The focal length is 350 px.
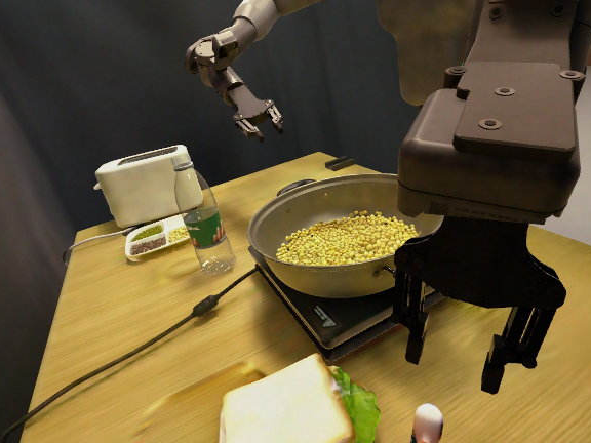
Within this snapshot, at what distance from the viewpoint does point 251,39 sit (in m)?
0.887

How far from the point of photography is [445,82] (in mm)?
114

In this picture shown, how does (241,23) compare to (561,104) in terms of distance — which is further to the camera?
(241,23)

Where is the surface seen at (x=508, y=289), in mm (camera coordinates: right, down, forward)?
(117, 38, 191)

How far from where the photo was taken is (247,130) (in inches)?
27.03

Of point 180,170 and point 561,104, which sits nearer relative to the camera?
point 561,104

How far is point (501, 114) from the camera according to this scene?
88 mm

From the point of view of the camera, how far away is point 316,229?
61.6 cm

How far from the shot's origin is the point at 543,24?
0.427 feet

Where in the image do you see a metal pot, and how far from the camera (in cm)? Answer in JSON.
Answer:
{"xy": [273, 232], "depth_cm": 57.4}

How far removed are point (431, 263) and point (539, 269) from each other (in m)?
0.054

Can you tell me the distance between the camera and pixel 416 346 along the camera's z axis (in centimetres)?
22.5

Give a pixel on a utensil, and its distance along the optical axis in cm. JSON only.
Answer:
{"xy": [428, 423], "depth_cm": 19.9}

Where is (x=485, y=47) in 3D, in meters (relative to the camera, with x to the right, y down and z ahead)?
(0.072, -0.065, 0.131)

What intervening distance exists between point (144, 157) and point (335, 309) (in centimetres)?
77.9

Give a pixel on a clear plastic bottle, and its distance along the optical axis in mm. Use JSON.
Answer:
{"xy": [203, 239], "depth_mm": 636}

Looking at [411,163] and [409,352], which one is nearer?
[411,163]

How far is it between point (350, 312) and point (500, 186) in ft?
1.218

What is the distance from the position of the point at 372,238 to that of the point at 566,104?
1.529 ft

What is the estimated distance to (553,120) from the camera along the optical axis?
0.272 ft

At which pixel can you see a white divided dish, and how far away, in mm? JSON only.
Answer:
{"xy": [174, 222], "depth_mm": 936}
